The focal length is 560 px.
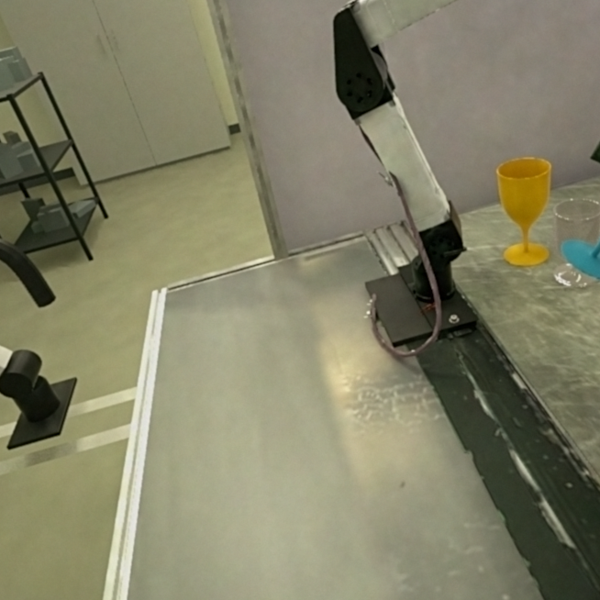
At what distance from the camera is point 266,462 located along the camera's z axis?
28.70 inches

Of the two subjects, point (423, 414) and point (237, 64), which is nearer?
point (423, 414)

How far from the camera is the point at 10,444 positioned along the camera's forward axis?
2.869ft

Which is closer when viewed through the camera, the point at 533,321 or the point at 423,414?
the point at 423,414

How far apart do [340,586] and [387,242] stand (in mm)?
689

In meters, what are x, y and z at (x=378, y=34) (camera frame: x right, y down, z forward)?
(0.098, -0.330, 0.675)

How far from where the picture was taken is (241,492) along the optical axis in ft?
2.301

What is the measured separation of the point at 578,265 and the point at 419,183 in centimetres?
24.5

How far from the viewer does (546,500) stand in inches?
23.46

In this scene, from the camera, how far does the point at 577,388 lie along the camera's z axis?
0.706 meters

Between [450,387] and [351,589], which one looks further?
[450,387]

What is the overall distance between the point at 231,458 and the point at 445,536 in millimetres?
291

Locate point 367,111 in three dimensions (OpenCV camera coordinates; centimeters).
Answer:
(9.0, -25.1, 73.0)

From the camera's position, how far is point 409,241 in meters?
1.102

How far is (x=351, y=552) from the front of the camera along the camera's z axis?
602 millimetres

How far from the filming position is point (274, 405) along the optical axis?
811 millimetres

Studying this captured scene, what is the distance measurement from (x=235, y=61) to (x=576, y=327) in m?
0.694

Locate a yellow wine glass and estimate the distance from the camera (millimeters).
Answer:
[513,182], 860 millimeters
